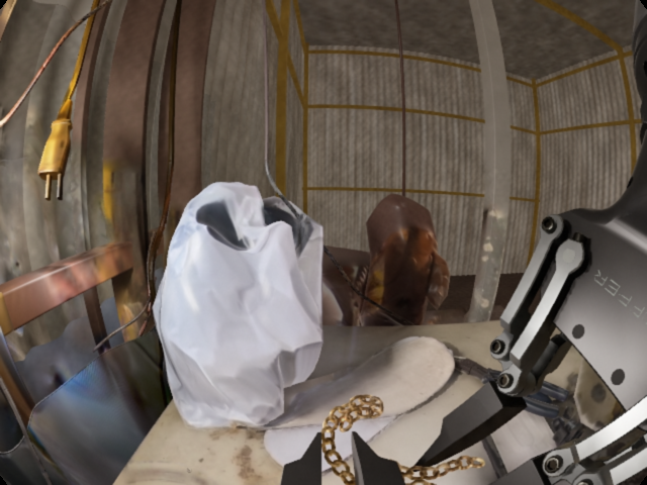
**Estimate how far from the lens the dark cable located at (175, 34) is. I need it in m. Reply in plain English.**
It's about 0.221 m away.

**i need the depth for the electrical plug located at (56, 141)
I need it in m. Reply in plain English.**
I'd say 0.113 m.

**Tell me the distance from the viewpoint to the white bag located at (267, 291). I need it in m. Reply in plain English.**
0.189 m, roughly.

